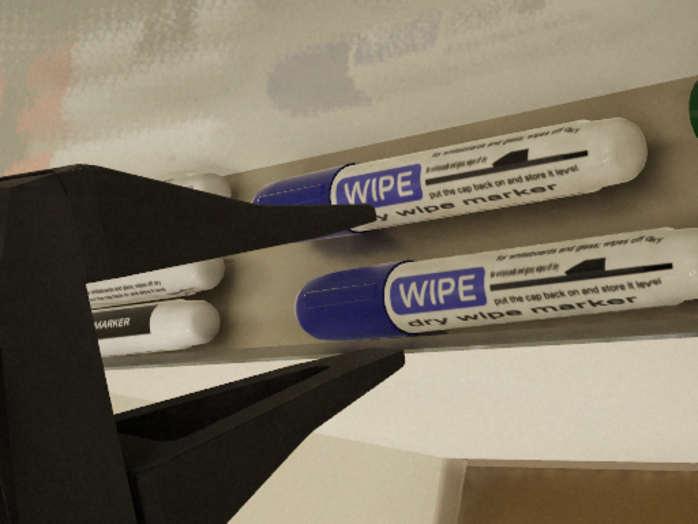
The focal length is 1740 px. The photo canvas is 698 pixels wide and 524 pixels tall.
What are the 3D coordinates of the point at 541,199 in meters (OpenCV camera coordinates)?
(0.045, -0.014, 0.406)

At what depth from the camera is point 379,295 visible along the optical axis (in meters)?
0.429

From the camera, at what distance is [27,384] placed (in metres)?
0.295

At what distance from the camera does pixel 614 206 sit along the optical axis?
397 millimetres

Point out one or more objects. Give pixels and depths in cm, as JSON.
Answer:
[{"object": "marker", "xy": [653, 283], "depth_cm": 36.2}]

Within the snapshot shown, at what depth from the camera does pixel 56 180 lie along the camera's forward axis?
296 mm

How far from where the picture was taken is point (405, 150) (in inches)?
18.31

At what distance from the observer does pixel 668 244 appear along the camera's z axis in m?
0.359

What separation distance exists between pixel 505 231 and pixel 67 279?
0.156m

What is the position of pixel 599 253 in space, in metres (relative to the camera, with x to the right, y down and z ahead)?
(0.054, -0.002, 0.373)

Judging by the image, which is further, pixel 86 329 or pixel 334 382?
pixel 334 382

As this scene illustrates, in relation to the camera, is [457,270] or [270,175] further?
[270,175]

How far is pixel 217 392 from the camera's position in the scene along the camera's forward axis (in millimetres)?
358

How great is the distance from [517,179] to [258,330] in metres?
0.126

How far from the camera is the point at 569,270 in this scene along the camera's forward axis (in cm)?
37.9

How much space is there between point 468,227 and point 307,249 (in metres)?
0.069

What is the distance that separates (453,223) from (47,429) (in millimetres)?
171

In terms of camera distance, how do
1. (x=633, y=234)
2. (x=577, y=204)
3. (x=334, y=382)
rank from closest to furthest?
1. (x=334, y=382)
2. (x=633, y=234)
3. (x=577, y=204)
